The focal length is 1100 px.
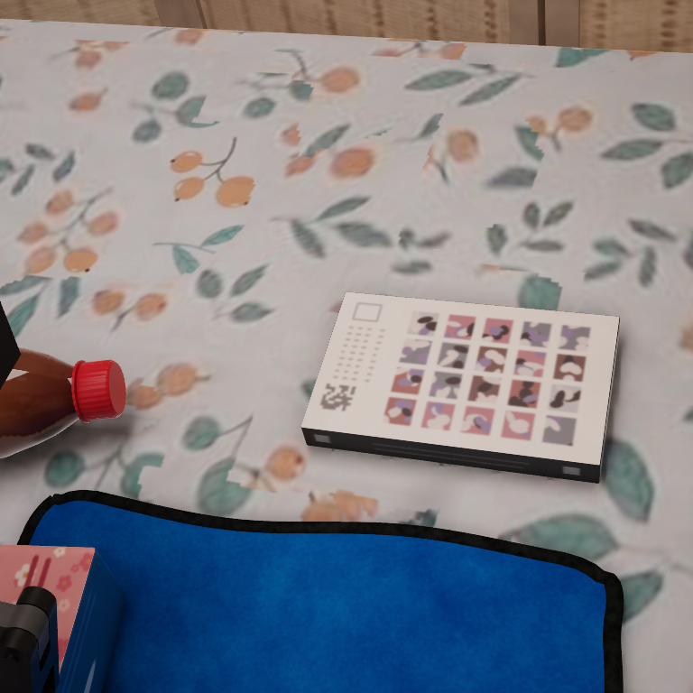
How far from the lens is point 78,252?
2.302 feet

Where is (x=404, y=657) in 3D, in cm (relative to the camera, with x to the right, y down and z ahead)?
(2.6, 13.9, 49.1)

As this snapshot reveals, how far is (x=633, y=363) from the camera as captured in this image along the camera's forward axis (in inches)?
22.92

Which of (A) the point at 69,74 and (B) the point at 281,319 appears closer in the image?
(B) the point at 281,319

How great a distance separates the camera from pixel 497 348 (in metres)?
0.578

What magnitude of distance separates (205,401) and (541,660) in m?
0.234

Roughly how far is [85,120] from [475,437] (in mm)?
408

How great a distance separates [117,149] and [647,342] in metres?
0.389

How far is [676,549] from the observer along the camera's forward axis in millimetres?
510

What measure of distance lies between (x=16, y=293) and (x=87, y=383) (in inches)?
5.86

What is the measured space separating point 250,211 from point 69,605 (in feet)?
0.998

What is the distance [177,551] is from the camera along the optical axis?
0.544 m

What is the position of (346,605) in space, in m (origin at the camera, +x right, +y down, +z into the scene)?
(0.000, 0.121, 0.511)

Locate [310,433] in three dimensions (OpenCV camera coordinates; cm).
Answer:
(-1.8, 4.5, 56.8)

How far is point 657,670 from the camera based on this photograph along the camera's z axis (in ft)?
1.565

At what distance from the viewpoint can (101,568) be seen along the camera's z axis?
50.1 centimetres

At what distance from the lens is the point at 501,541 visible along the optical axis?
1.708 feet

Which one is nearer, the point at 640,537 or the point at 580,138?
the point at 640,537

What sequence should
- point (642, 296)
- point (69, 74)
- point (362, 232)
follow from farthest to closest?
1. point (69, 74)
2. point (362, 232)
3. point (642, 296)

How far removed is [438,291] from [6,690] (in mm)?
352

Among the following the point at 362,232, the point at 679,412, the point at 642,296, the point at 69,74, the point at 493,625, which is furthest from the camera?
the point at 69,74

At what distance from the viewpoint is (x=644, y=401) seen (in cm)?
56.5
